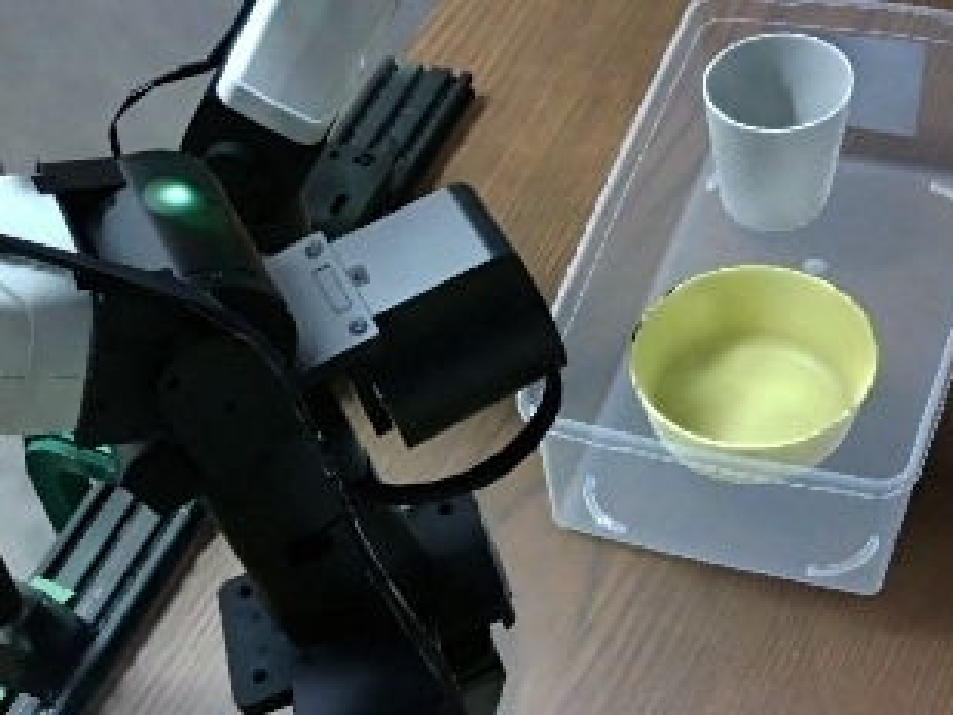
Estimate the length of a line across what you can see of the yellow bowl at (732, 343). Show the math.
Actual span ≈ 11.8 cm
Opposite edges: (632, 337), (872, 385)
Apparent span = √((872 − 632)² + (385 − 337)²) = 245 px
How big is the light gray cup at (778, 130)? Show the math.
Actual span ≈ 10.3 cm
Opposite edges: (778, 34), (778, 231)
Apparent span = 231 − 34 = 197 px
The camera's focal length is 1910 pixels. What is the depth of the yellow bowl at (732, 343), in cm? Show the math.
Depth = focal length × actual span / apparent span = 1910 × 11.8 / 245 = 92.0 cm
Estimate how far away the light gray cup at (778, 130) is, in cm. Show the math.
Depth = focal length × actual span / apparent span = 1910 × 10.3 / 197 = 99.9 cm
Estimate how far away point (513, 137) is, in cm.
113.4
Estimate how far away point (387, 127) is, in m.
1.14
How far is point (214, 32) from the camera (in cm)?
180.4
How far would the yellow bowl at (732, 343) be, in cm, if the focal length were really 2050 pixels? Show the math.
Depth = focal length × actual span / apparent span = 2050 × 11.8 / 245 = 98.7 cm
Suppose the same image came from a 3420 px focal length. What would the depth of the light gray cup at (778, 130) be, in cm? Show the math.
Depth = focal length × actual span / apparent span = 3420 × 10.3 / 197 = 178.8 cm
